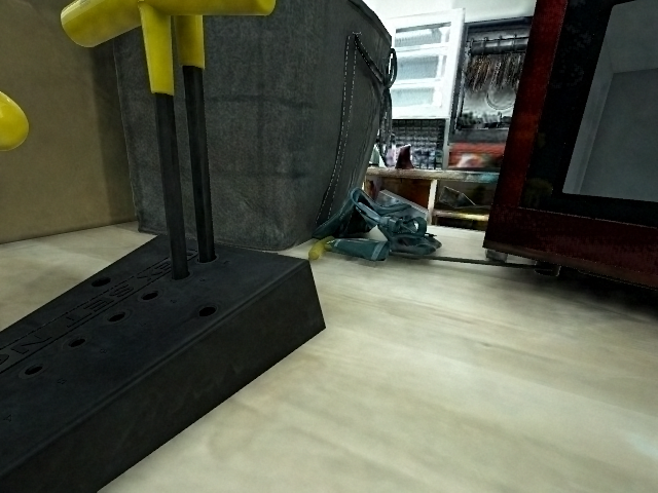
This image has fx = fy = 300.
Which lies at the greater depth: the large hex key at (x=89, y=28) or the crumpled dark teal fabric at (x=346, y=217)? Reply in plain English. I'd go with the crumpled dark teal fabric.
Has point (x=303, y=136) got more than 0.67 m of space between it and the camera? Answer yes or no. no
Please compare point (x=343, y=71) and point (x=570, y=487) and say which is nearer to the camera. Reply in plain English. That's point (x=570, y=487).
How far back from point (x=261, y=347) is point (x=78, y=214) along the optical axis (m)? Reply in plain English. That's about 0.243 m.
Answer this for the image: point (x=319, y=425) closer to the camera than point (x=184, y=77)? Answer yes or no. yes
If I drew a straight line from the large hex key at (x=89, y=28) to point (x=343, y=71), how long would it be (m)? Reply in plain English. 0.295 m
